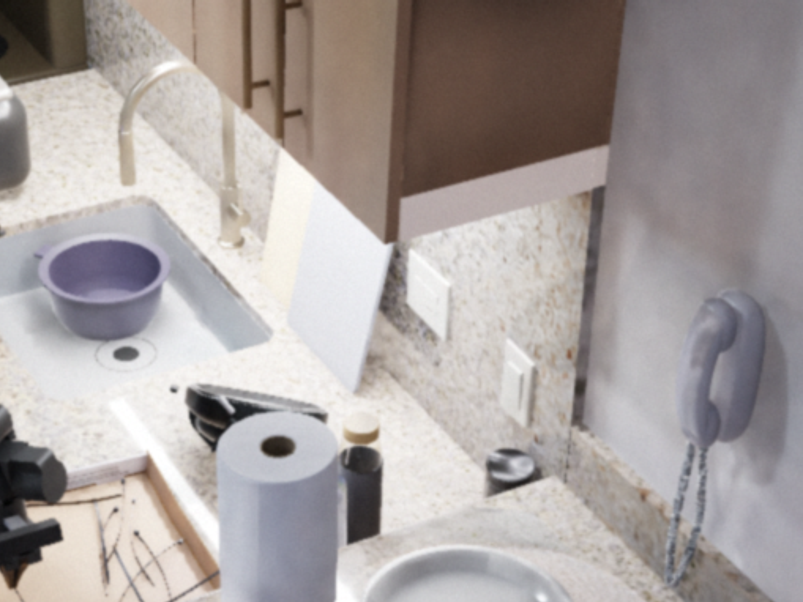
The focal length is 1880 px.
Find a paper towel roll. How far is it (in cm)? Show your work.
Position in the image: (294, 590)
Edges: (219, 535), (339, 535)
Apparent size = 339 - 219 = 120 px
Actual size ≈ 14.7 cm
Distance from the camera = focal length · actual size / apparent size = 1880 · 14.7 / 120 = 230.3 cm
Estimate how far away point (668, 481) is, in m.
2.450
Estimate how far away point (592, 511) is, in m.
2.607
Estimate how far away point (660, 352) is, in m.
2.381
